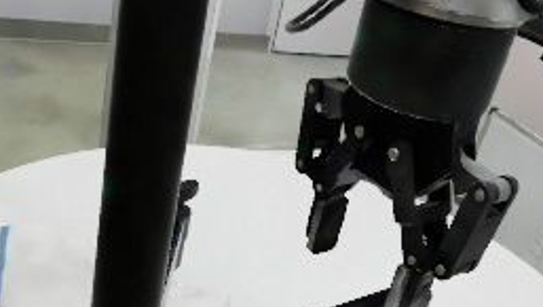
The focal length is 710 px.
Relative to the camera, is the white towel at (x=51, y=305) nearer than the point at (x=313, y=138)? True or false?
false

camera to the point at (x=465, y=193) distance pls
34.5 centimeters

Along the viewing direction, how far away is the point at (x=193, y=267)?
86.3 centimeters

